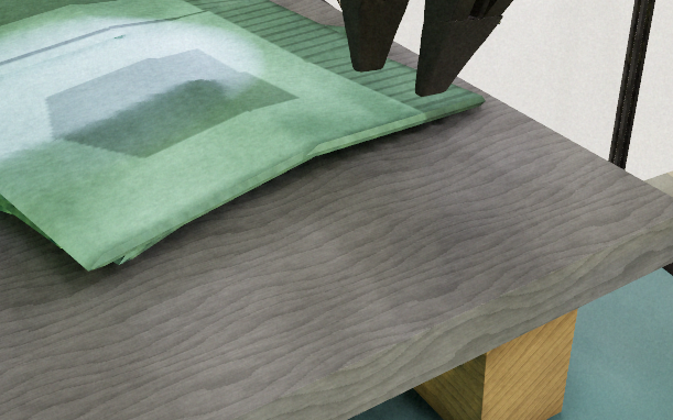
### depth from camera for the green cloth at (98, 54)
35.1 centimetres.

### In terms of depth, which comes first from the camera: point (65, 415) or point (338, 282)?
Point (65, 415).

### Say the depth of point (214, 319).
24.1 centimetres.

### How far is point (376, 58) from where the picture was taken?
30.9 centimetres.

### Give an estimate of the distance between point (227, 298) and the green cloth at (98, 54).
15.1 centimetres.

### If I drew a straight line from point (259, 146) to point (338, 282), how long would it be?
5.9 centimetres.

